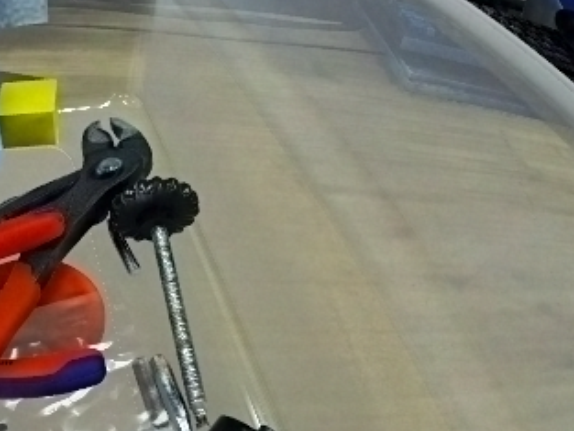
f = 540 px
Input: Identify whichever of the small yellow block at x=33, y=123 and the point at x=123, y=250 lies farther from the camera.
Output: small yellow block at x=33, y=123
Input: Which object lies further away from the lens, the long thumb screw at x=164, y=206 or the point at x=8, y=228?
Output: long thumb screw at x=164, y=206
Input: Which is the closer of the two, the point at x=96, y=369 or the point at x=11, y=277?
Output: point at x=96, y=369
Input: I want to know how far the point at x=10, y=131 is from the camera. Measure in centimetres. Just the number.
Output: 24.6
Input: What is the depth value of the point at x=494, y=2 in centimetres? Just the number.
Output: 78.6
Input: What's the straight distance from the long thumb screw at x=164, y=206 over to the point at x=96, y=369 in centimetres? Just the number.
Output: 8.4
